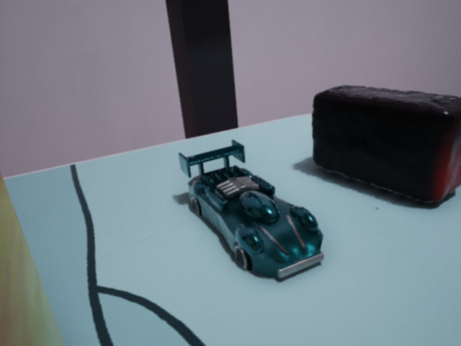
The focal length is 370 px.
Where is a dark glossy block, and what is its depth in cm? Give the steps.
Location: (390, 125)
Opposite edges: (382, 188), (392, 89)
Size in pixels = sqrt((392 - 382)^2 + (188 - 89)^2) = 100 px
Physical size: about 4.3 cm
Distance from the camera = focal length * physical size / size in pixels = 370 * 4.3 / 100 = 15.9 cm
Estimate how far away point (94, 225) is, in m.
0.155
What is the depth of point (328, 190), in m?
0.165
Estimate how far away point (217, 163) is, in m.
0.206
